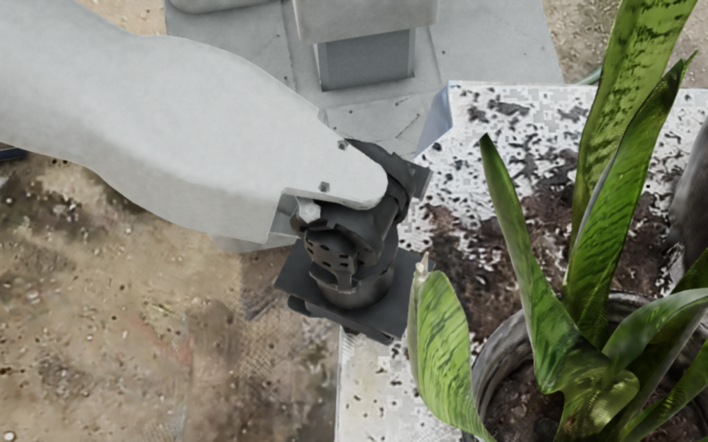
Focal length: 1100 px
Question: Depth-wise, which is further back, pixel [418, 134] or the potted snake plant located at [523, 369]?
Answer: Pixel [418, 134].

Question: Depth-wise, which is further back, pixel [503, 4] or pixel [583, 441]?
Answer: Pixel [503, 4].

Question: what is distance of pixel [158, 114] to the camera
I need it in cm.
Answer: 65.1 centimetres.

Question: How far into the scene is pixel [164, 137], counting from the camera in cm?
Answer: 64.6 centimetres.

Question: Give an estimate of the distance between pixel [131, 88] and the potted snake plant located at [523, 369]. I need it in cm.
Answer: 35.2 centimetres.

Question: What is the Euclidean distance between pixel [164, 137] and pixel [503, 4] in cm?
Answer: 91.0 centimetres.

Question: Estimate the distance from the camera to pixel [131, 88]. I need it in cm.
Answer: 65.5 centimetres.

